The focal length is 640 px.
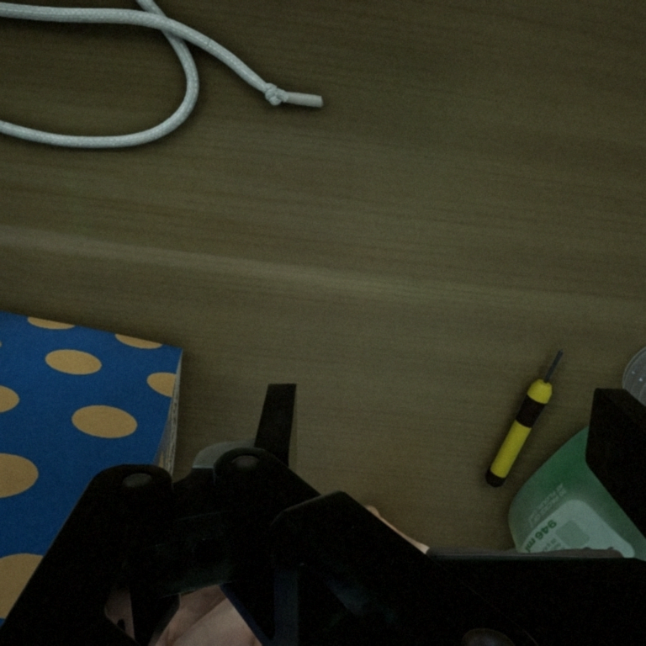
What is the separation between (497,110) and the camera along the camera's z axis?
346 mm

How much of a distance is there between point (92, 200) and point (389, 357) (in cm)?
19.9

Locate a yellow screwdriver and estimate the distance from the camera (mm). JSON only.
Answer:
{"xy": [534, 408], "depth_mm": 401}

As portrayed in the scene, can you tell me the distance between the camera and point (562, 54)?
1.100ft

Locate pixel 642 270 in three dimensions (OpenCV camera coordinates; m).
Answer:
(0.190, -0.031, 0.381)

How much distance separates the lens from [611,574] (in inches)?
3.61

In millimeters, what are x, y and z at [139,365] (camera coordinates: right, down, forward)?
(-102, 24, 355)

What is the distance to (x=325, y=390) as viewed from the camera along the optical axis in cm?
41.1

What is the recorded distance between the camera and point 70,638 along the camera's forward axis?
0.250ft

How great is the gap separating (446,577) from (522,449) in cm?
37.2

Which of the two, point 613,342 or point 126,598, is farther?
point 613,342

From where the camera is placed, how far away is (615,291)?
38.6 centimetres

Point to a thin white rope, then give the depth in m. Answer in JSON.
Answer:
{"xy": [39, 13], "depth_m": 0.317}

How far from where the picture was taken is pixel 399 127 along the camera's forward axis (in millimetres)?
349

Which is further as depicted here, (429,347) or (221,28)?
(429,347)

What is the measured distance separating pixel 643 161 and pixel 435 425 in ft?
0.65

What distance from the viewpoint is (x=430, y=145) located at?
35.3 centimetres

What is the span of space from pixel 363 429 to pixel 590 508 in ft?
0.47

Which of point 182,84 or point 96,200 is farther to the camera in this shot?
point 96,200
